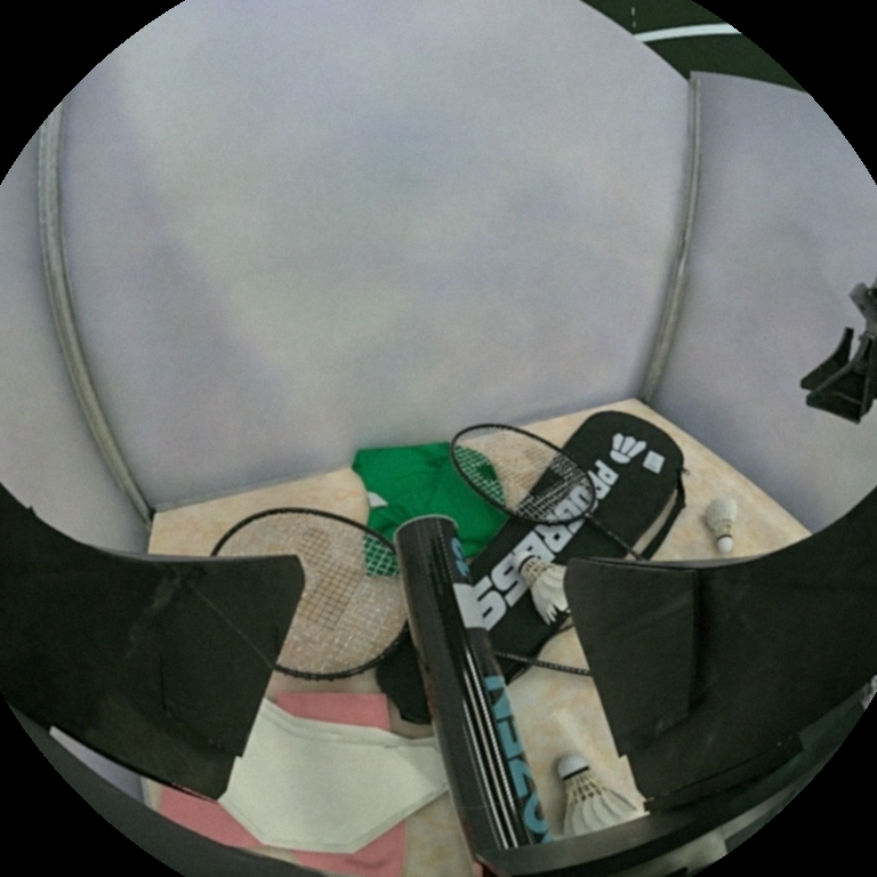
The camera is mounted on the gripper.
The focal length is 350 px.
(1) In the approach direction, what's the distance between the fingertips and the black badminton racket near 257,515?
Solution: roughly 232 millimeters
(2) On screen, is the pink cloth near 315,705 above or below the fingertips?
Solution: below
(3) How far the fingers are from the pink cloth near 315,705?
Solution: roughly 289 millimeters
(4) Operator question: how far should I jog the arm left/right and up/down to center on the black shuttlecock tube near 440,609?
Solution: right by 3 millimeters / down by 164 millimeters
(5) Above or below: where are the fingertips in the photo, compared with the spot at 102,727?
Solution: above
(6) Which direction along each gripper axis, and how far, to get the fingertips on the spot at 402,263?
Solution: left by 49 millimeters / up by 96 millimeters / forward by 435 millimeters
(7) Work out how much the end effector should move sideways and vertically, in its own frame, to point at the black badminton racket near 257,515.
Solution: left by 224 millimeters / down by 184 millimeters
